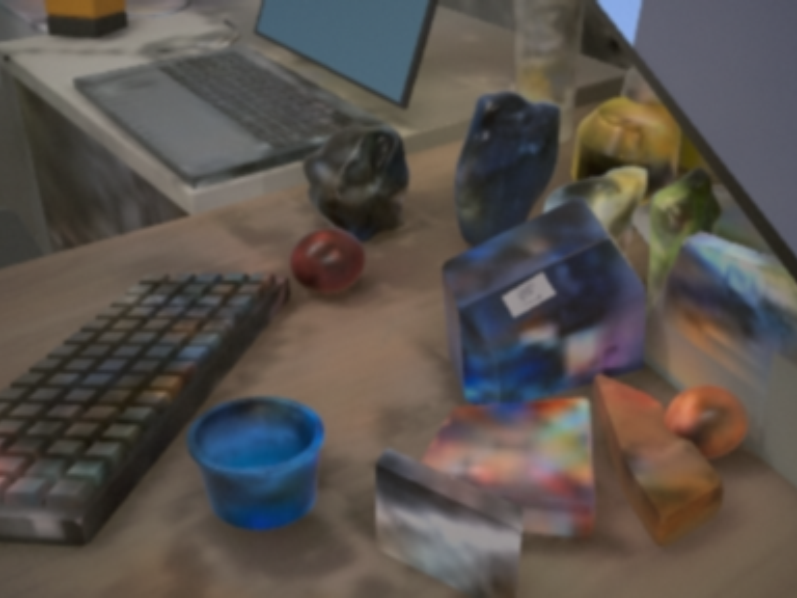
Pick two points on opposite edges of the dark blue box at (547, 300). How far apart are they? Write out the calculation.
Actual size: about 12.4 cm
Edges: (446, 330), (636, 275)
Size in pixels = sqrt((636 - 446)^2 + (330 - 275)^2) = 198 px
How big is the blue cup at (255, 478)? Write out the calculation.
Actual size: about 7.3 cm
Edges: (255, 397), (255, 529)
Size in pixels = 529 - 397 = 132 px
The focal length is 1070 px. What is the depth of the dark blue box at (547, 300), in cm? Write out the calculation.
Depth = focal length * actual size / size in pixels = 1070 * 12.4 / 198 = 67.0 cm
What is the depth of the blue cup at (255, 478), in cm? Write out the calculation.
Depth = focal length * actual size / size in pixels = 1070 * 7.3 / 132 = 59.2 cm
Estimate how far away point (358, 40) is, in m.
1.147
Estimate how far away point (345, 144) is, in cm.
85.6
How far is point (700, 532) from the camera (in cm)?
56.5
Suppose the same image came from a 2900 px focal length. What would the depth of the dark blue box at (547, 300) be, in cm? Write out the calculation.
Depth = focal length * actual size / size in pixels = 2900 * 12.4 / 198 = 181.6 cm
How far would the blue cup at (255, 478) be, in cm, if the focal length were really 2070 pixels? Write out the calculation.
Depth = focal length * actual size / size in pixels = 2070 * 7.3 / 132 = 114.5 cm
